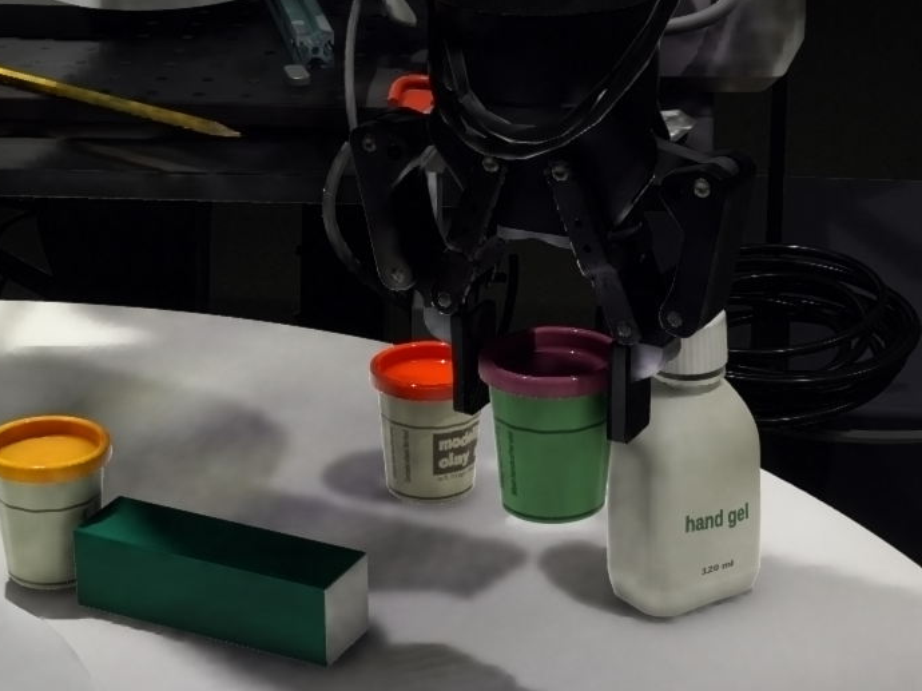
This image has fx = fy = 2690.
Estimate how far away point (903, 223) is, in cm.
204.7
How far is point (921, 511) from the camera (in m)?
1.767
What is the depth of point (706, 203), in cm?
86.2
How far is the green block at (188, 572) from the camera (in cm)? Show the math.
Physical size ≈ 11.8 cm
Edge pixels: (73, 546), (368, 614)
Size in pixels = √((368 − 73)² + (614 − 546)²) = 303 px
Distance from the camera = focal length × physical size ÷ size in pixels = 2690 × 11.8 ÷ 303 = 104.8 cm
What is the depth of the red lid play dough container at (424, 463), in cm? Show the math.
Physical size ≈ 4.0 cm
Edge pixels: (382, 445), (476, 454)
Size in pixels = √((476 − 382)² + (454 − 445)²) = 94 px
Distance from the camera = focal length × physical size ÷ size in pixels = 2690 × 4.0 ÷ 94 = 114.5 cm
